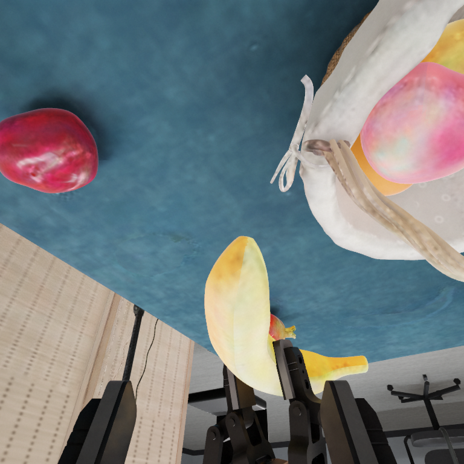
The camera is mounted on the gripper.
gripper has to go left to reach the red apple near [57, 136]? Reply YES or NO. YES
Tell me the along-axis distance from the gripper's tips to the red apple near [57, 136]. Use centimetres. About 20.1cm, forward only.
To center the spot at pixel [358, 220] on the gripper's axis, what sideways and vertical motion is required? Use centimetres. You'd move 11.4cm to the right and 1.8cm down.
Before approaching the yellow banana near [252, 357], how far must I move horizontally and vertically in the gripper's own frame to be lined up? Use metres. Go 0.013m to the right and 0.048m down.
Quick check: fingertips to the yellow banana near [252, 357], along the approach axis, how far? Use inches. Roughly 2.3in.
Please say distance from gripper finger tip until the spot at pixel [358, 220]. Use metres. Something like 0.216m.
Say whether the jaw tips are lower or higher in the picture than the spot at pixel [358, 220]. The jaw tips are lower in the picture.
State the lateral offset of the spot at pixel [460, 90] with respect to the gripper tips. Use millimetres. About 130mm to the right.
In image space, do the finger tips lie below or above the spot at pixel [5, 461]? In the image, the finger tips are above the spot at pixel [5, 461].
